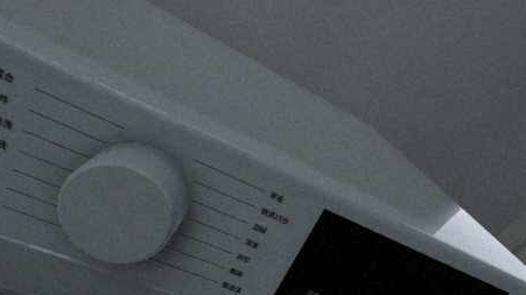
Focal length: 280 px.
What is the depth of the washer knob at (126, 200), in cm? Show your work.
True span ≈ 5.7 cm
Endpoints: (79, 248), (170, 157)
Apparent span = sqrt((170 - 79)^2 + (248 - 157)^2) = 129 px
Depth = focal length * true span / apparent span = 280 * 5.7 / 129 = 12.4 cm
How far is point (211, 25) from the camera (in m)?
0.62
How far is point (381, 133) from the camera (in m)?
0.74
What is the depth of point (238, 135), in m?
0.16
